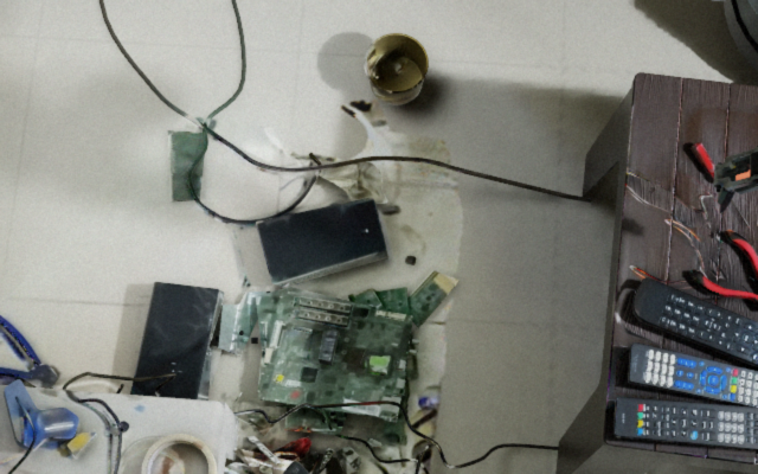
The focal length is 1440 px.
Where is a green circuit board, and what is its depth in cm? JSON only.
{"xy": [327, 343], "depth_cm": 194.6}
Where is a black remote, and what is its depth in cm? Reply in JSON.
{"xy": [687, 424], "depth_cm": 158.8}
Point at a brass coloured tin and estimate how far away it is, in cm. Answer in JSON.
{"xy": [400, 71], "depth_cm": 210.1}
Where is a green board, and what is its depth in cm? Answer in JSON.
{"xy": [434, 293], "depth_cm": 200.7}
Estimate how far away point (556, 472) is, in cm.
193.8
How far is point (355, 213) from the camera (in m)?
2.008
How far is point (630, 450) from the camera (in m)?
1.640
